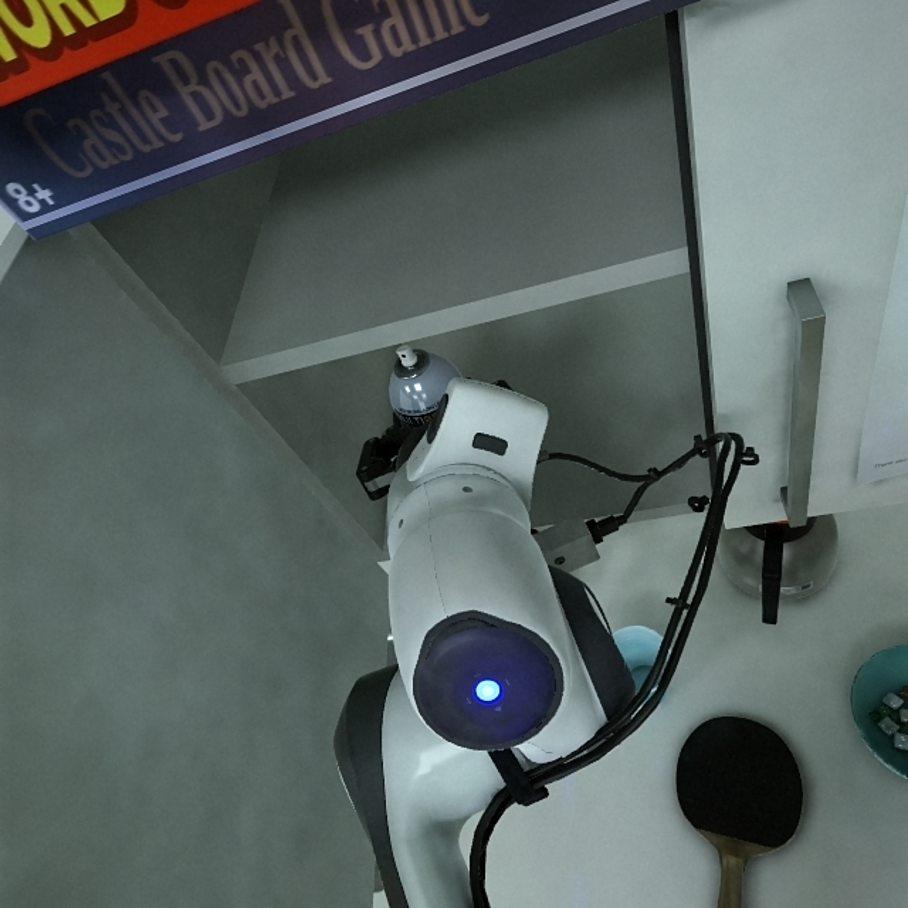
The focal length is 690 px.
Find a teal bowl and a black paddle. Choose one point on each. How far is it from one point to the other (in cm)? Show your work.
Teal bowl: at (864, 698), depth ≈ 90.9 cm
Black paddle: at (715, 789), depth ≈ 90.7 cm
Difference across the image ≈ 22.8 cm
Depth difference = 90.9 - 90.7 = 0.2 cm
Straight-line distance = sqrt(difference across the image^2 + depth difference^2) = sqrt(22.8^2 + 0.2^2) = 22.8 cm
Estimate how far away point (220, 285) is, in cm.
51.4
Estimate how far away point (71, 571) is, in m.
0.335
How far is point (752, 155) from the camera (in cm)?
33.7
